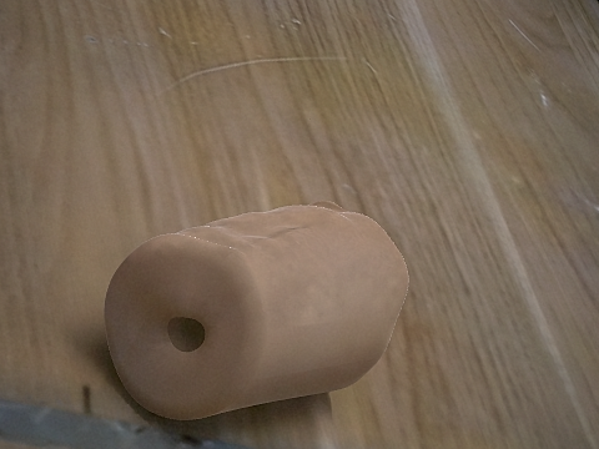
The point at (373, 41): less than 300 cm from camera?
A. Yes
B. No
A
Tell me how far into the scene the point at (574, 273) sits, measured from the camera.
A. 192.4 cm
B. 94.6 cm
B
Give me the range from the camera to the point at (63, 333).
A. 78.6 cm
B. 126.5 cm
A
